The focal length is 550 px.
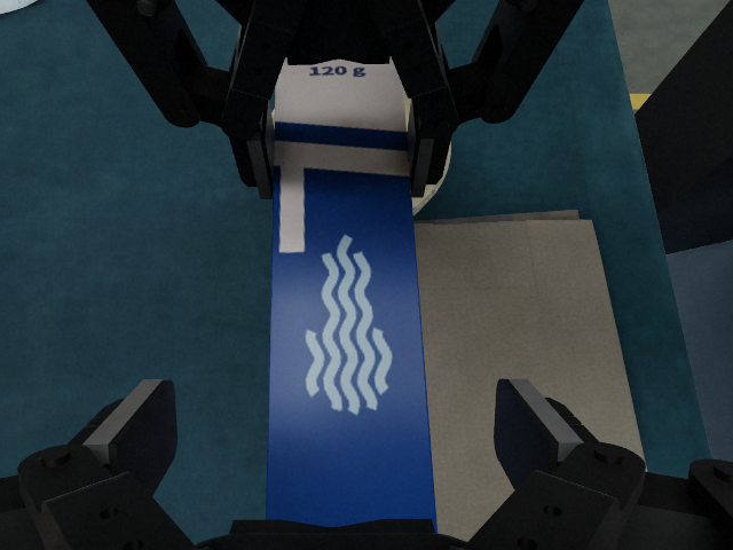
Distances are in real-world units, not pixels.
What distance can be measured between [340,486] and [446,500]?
0.173 metres

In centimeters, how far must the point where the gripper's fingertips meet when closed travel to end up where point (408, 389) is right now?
4.2

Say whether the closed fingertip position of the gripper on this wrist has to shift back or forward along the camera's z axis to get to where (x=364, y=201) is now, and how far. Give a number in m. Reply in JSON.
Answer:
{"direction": "forward", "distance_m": 0.059}

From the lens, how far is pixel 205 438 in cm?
33.5

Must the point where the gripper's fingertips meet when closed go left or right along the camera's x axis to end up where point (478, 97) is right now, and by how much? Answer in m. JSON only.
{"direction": "right", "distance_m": 0.046}

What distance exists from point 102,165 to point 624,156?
0.386 metres

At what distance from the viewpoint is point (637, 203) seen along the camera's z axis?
40.3 centimetres

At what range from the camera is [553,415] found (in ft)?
0.397

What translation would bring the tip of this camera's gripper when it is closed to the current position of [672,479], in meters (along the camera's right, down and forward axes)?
(0.065, 0.002, -0.047)

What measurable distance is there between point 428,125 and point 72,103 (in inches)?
13.39

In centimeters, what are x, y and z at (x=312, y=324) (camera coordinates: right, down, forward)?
(-1.9, 1.8, 19.3)

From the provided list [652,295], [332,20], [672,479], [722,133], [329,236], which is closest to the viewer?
[672,479]

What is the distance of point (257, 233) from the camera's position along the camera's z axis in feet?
1.252

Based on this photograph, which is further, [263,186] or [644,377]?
[644,377]

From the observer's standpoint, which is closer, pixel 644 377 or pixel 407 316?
pixel 407 316

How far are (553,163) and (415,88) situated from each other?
0.274 meters

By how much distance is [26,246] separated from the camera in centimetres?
37.0

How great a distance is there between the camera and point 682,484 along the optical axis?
103 mm

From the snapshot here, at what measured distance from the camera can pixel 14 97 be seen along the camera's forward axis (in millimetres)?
409

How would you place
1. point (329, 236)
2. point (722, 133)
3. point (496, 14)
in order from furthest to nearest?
point (722, 133)
point (329, 236)
point (496, 14)

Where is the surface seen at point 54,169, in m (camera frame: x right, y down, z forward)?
(-0.228, -0.077, 0.391)

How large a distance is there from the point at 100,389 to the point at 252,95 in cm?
25.1

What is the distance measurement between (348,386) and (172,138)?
0.294 metres

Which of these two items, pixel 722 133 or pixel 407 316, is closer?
pixel 407 316

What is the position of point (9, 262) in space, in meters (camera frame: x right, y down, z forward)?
(-0.244, -0.008, 0.366)

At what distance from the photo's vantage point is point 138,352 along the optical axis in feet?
1.150

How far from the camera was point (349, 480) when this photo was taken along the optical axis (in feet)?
0.579
